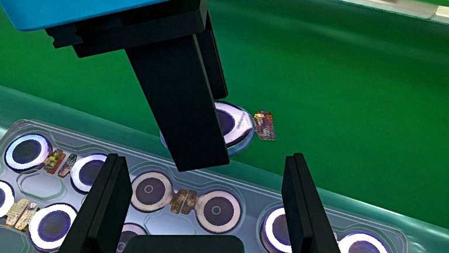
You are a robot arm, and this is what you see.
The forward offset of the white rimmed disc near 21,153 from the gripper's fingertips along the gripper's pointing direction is 154 mm.
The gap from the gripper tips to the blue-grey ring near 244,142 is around 26 mm.
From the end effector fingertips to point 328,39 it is 400 mm.
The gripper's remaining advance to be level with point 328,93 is 266 mm.
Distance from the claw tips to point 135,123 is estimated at 277 mm.
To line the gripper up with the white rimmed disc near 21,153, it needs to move 196 mm left.
